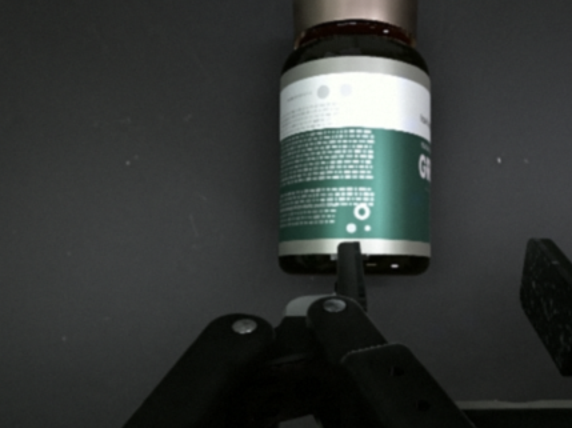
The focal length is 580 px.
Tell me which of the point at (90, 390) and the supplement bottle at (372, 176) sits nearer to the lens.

The supplement bottle at (372, 176).

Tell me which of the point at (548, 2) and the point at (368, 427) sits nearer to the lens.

The point at (368, 427).

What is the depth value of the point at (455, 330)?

268 mm.

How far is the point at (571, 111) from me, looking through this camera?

276 mm.

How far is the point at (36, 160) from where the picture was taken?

290 mm.

